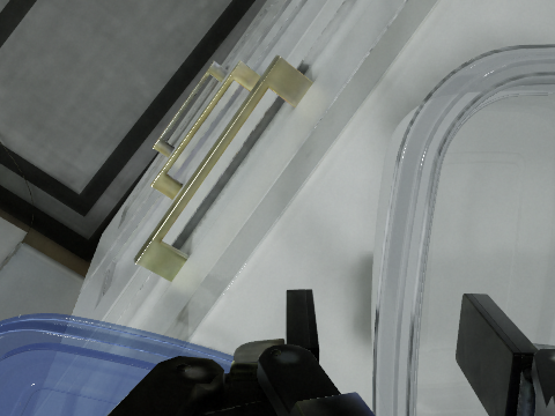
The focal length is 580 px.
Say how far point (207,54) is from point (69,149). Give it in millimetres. 307 millimetres
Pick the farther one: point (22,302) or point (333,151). point (22,302)
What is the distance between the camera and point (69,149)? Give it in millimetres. 1093 millimetres
